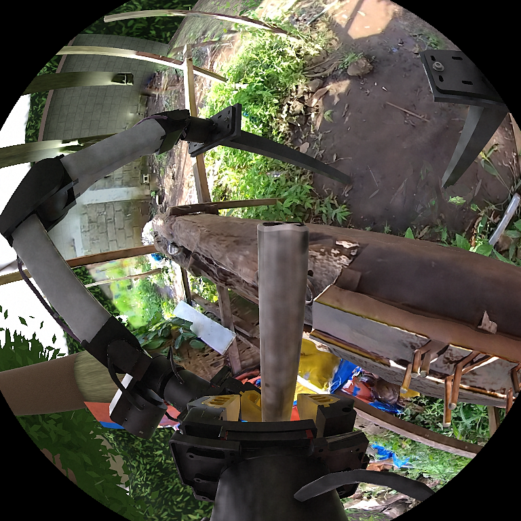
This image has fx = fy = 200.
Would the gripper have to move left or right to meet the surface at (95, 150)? Left
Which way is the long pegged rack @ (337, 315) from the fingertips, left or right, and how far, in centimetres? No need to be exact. Right: 8 centimeters
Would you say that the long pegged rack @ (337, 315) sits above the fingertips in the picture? Yes
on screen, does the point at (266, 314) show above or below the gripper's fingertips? Above
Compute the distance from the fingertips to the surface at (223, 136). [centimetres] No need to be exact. Approximately 45 centimeters
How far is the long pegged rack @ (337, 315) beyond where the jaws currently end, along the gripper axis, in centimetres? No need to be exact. Approximately 6 centimeters
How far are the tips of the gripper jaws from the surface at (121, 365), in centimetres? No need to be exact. Approximately 16 centimeters
